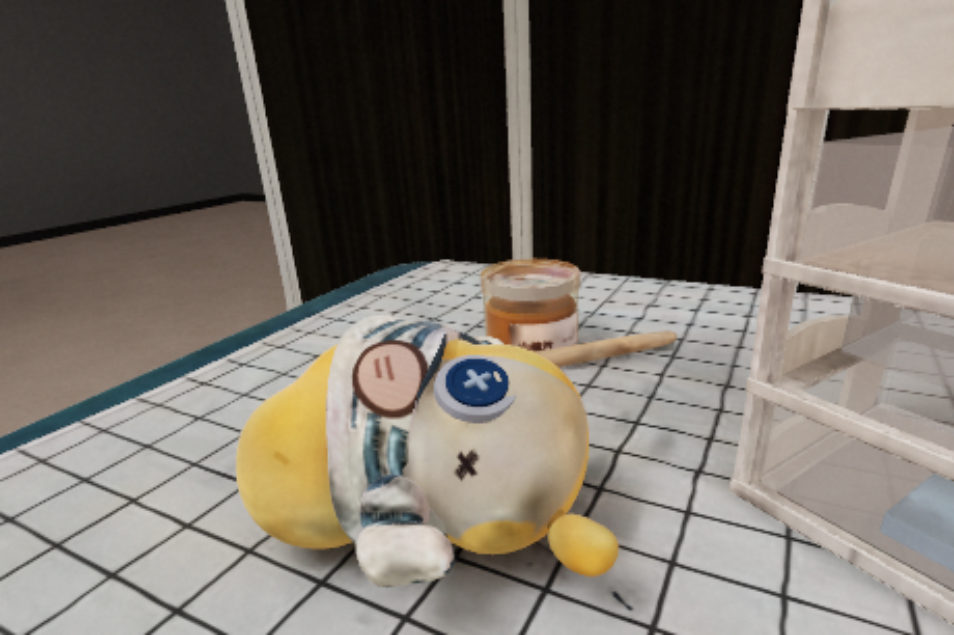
the yellow plush toy at [469, 472] how wide
A rough figure will do. -> Somewhere near 16 cm.
How far off is the yellow plush toy at [469, 472] from whoever took this picture? A rough figure will do. -> Close to 23 cm.
